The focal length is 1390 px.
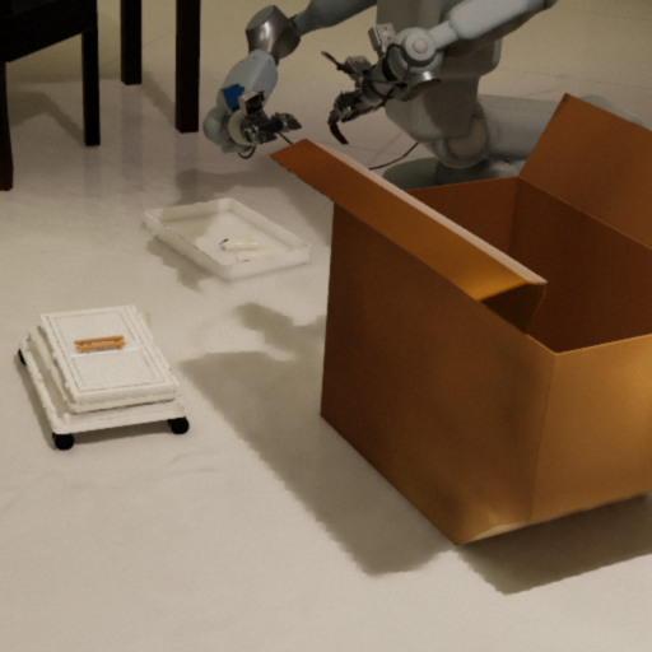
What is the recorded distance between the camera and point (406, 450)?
248.0 cm

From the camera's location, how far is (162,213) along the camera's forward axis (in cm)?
364.6

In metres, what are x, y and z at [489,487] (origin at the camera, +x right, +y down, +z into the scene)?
(0.265, 0.261, 2.255)

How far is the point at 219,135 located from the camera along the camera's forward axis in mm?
3048

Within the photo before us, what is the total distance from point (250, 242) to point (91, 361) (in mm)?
920

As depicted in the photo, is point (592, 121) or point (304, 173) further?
point (592, 121)

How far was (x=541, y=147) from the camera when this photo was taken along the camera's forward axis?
2743 mm

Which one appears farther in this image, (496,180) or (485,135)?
(485,135)

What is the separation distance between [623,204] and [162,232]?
55.19 inches

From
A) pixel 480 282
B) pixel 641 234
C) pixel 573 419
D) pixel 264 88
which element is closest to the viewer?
pixel 480 282

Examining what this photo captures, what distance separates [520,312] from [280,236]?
1.531 metres

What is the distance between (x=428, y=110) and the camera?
2981 millimetres

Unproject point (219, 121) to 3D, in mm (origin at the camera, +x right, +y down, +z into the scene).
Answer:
(-232, -446, 3038)

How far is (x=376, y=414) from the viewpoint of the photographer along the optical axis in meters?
2.561

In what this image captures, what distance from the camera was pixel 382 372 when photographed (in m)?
2.516

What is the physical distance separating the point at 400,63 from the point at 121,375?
793mm

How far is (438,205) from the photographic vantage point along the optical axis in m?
2.701
